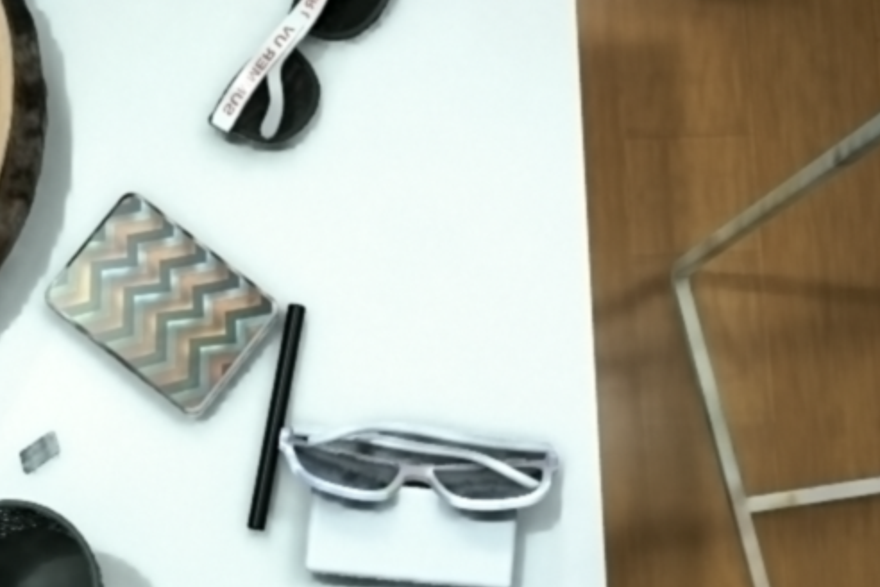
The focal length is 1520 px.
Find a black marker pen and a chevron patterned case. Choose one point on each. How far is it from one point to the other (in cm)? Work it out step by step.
Black marker pen: at (287, 362), depth: about 82.4 cm
Chevron patterned case: at (192, 314), depth: about 81.9 cm
Offset in the image plane: about 5.7 cm
Depth offset = 82.4 - 81.9 = 0.5 cm
Distance = sqrt(offset in the image plane^2 + depth offset^2) = sqrt(5.7^2 + 0.5^2) = 5.7 cm
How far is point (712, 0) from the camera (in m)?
1.64
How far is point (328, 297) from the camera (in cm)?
83.8
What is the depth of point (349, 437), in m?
0.82
